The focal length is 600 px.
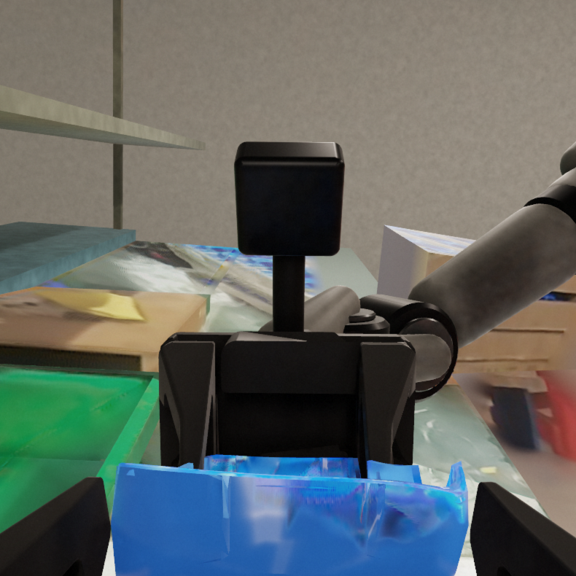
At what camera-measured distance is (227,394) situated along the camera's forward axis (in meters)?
0.248

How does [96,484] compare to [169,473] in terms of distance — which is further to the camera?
[96,484]

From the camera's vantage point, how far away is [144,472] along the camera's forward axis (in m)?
0.073

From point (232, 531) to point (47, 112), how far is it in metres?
0.941

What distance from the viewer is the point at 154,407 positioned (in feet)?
1.718

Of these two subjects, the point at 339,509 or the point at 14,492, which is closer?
the point at 339,509

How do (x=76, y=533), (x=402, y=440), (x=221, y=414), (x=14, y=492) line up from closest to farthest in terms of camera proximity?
(x=76, y=533), (x=402, y=440), (x=221, y=414), (x=14, y=492)

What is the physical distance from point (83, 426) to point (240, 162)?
44.7cm

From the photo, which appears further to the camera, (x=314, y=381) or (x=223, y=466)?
(x=314, y=381)

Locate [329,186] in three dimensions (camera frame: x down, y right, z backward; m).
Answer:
(-0.038, 0.016, -0.230)

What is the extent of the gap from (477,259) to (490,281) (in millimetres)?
18

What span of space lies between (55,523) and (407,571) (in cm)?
5.2

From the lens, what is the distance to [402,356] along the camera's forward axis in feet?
0.693

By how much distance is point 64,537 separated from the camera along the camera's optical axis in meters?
0.091

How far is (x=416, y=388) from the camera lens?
36.6 centimetres

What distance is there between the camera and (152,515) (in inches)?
2.77

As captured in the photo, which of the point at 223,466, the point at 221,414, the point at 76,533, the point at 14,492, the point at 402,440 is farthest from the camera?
the point at 14,492

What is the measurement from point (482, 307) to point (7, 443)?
471 mm

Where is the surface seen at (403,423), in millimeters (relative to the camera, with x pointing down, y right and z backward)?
(50, 43, -221)

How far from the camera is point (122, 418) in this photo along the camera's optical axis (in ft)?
1.940

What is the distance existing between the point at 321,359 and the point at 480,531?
0.120m

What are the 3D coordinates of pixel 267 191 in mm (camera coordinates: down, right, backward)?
(-37, -8, -232)

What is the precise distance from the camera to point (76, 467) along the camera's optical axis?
22.50 inches
